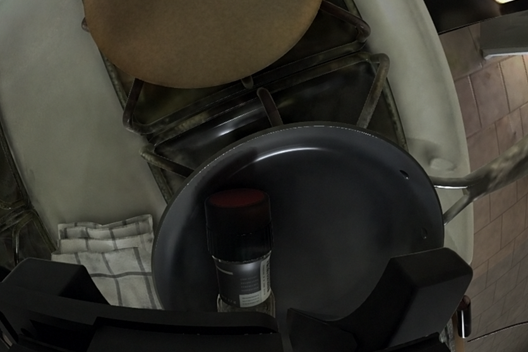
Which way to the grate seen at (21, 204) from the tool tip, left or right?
The grate seen at (21, 204)? left.
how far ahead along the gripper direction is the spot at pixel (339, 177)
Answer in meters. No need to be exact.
Around 0.06 m to go.
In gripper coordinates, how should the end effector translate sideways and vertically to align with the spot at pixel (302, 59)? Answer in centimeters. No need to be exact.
Move the gripper 5 cm to the right and 15 cm up.
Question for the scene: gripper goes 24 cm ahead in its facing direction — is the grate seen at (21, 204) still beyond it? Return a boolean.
false
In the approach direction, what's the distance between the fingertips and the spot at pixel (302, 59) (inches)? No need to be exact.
4 in.
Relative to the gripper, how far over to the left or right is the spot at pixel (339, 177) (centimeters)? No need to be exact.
It's 7 cm to the right.
